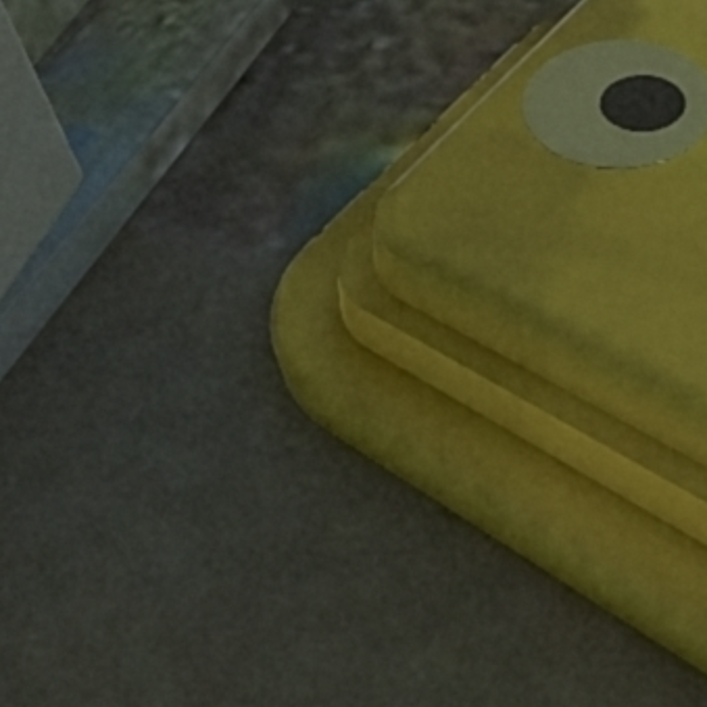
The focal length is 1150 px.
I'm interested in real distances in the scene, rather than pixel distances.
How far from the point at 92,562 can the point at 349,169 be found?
0.588 ft

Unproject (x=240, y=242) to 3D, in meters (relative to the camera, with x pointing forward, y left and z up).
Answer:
(0.440, 0.042, 0.043)

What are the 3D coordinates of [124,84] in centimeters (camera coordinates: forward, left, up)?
(45.9, 9.1, 10.8)

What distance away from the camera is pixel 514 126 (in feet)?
1.214

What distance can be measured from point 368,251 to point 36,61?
0.237 m

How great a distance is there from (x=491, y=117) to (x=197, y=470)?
0.492 ft

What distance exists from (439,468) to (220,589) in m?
0.075

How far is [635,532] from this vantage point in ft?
1.065

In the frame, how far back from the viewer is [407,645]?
336 millimetres

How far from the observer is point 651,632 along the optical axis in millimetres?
321

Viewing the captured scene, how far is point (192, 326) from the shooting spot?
1.376 feet

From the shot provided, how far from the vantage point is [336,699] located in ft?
1.083

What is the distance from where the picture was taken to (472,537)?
1.154 ft

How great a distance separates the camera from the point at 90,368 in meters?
0.416

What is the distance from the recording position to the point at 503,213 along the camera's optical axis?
0.348 metres

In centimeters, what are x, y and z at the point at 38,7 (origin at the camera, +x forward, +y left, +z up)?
(52.2, 14.3, 15.8)
